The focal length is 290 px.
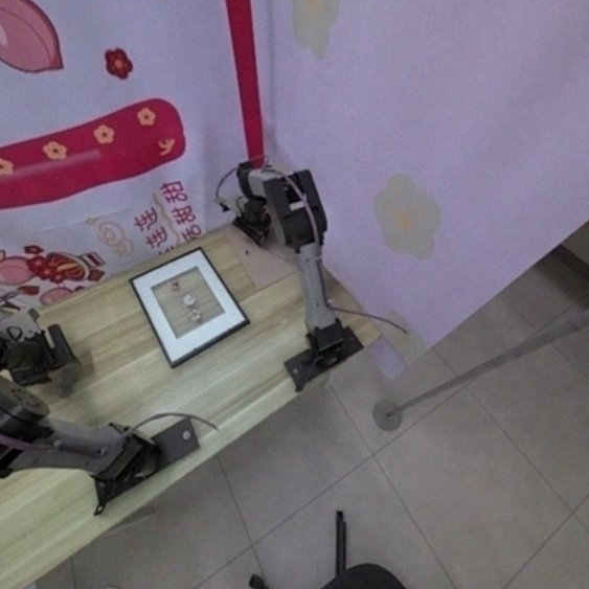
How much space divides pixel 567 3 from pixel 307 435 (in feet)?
4.729

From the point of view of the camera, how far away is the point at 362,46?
0.449m

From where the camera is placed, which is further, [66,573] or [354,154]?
[66,573]

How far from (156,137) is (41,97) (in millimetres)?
214

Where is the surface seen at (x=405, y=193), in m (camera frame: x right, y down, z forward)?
(0.199, -0.181, 0.500)

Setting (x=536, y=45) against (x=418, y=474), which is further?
(x=418, y=474)

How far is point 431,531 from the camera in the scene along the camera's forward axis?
1.175m

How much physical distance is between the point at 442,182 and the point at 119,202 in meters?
0.732

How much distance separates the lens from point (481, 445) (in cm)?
132.9

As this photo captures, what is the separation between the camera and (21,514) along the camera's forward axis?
0.607 metres

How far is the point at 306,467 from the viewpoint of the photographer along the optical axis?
128.5 cm

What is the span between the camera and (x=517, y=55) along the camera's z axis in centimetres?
28.8

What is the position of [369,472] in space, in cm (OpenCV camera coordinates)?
(33.7, 77.9, 127.6)

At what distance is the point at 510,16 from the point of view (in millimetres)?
284

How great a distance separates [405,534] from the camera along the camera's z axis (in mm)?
1172

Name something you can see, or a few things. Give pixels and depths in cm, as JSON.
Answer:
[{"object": "white mat insert", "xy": [198, 338], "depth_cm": 77.3}]

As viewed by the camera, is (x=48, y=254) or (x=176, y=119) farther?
(x=48, y=254)

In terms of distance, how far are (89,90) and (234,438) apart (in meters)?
0.770
